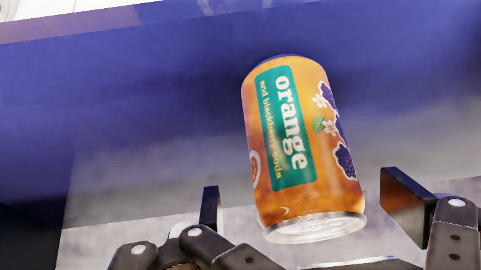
Q: What is the full left/right, up/down, forward/back move of the jaws toward the point at column 34, row 47? [cm]
A: left: 14.0, then up: 6.9, then forward: 3.7
Q: Compute the distance from the fingertips to the point at column 19, row 65. [cm] Number only.
A: 17.2
Q: How far would the fingers have to move in a straight line to touch the point at column 167, row 40? [cm] Number only.
A: 10.7
